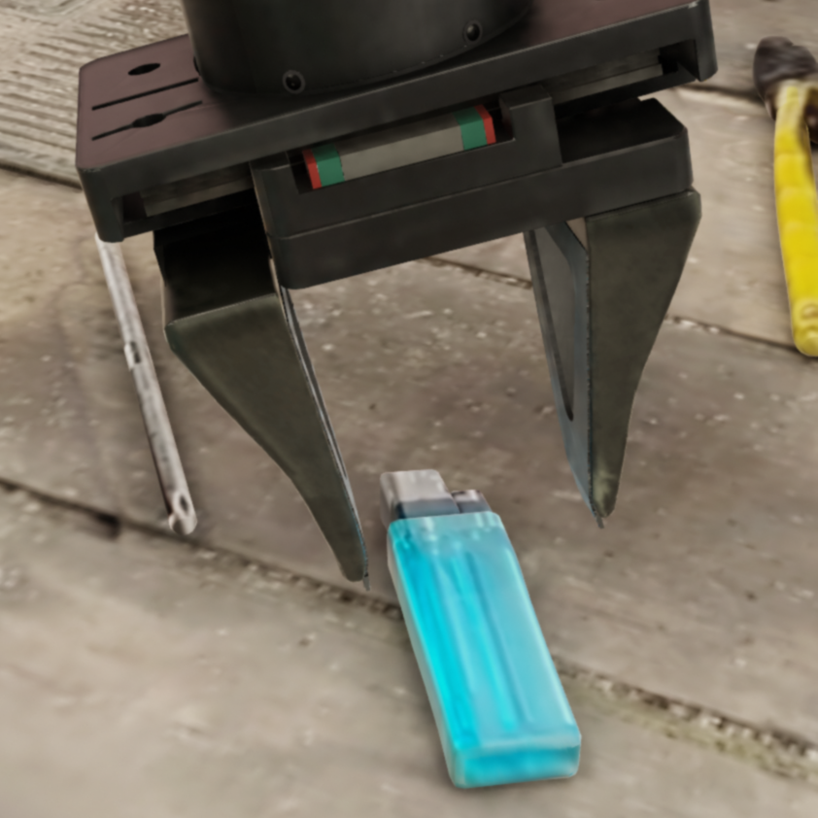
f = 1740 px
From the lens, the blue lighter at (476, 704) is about 315 mm away.
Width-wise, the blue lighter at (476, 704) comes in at 24 mm.
